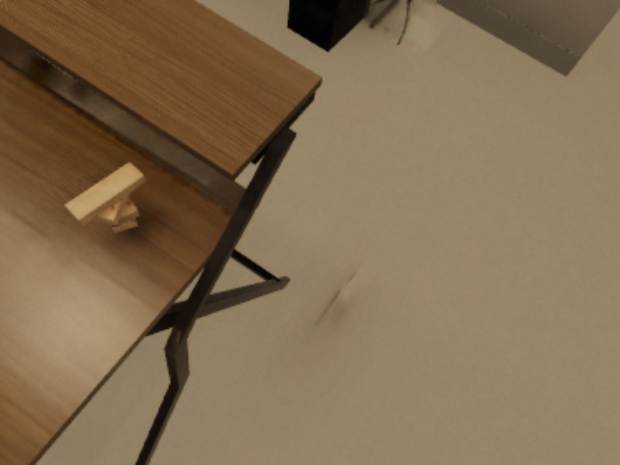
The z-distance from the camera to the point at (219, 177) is 767 millimetres.
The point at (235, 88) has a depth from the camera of 676 millimetres.
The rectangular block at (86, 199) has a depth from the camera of 630 millimetres.
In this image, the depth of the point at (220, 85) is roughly 675 millimetres.
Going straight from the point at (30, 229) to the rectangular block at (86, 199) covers 131 millimetres.
